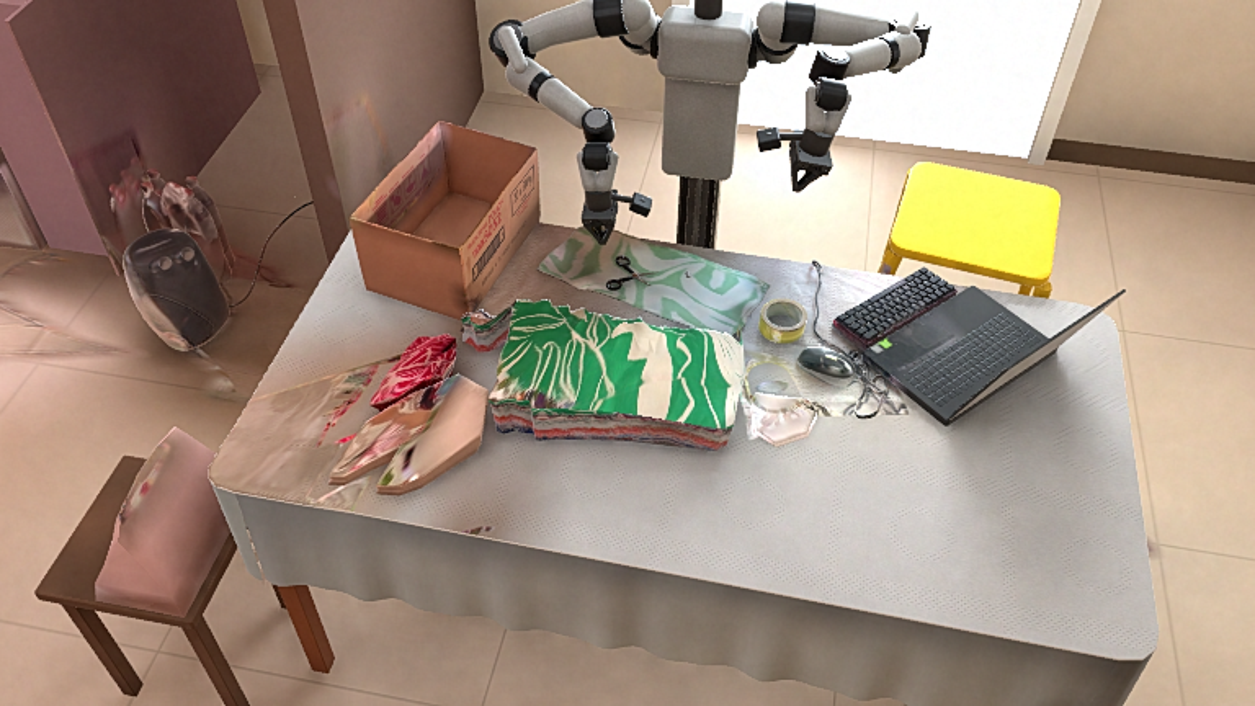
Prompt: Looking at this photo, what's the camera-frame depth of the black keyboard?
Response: 2.43m

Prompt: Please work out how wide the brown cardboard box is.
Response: 0.33m

